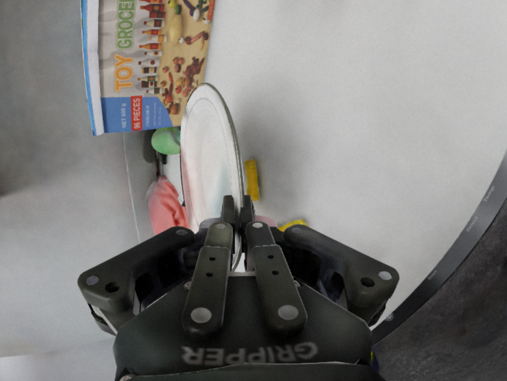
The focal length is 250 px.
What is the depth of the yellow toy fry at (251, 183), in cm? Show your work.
True size ~ 5.2 cm
Edge pixels: (249, 159), (253, 201)
Size in pixels = sqrt((253 - 249)**2 + (201 - 159)**2) = 42 px
Distance = focal length * true size / size in pixels = 250 * 5.2 / 42 = 31.0 cm
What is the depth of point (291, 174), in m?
0.25
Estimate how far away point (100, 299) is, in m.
0.07
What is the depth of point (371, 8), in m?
0.14
